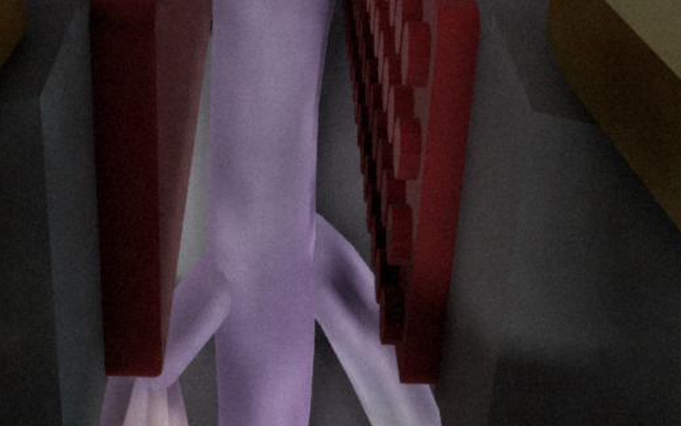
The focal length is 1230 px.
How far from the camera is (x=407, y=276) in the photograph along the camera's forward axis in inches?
2.55

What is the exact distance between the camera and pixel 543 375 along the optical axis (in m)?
0.050

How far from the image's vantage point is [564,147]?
4.5 centimetres

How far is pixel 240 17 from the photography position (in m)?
0.108

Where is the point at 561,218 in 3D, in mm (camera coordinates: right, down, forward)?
(8, 0, 46)

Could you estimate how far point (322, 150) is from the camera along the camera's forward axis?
133 millimetres

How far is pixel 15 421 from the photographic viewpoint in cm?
5.0

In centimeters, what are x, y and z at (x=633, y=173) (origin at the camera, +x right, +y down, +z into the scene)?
(1.1, -0.1, 4.5)

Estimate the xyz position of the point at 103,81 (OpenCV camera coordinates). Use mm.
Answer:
(-11, -6, 56)

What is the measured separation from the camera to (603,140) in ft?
0.145

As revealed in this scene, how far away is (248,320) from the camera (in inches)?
4.75

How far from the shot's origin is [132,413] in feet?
0.400
